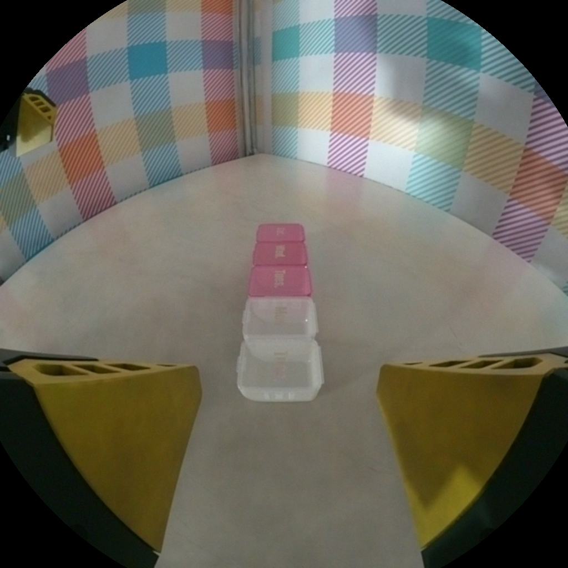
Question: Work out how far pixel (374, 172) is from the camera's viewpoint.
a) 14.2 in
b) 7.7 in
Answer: a) 14.2 in

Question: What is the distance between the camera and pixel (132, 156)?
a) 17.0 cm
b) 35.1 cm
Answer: b) 35.1 cm

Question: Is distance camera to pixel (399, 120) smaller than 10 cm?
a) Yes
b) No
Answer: b) No

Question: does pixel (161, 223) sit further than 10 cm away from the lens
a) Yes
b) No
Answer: a) Yes

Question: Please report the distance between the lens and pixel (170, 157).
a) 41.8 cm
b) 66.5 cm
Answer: a) 41.8 cm

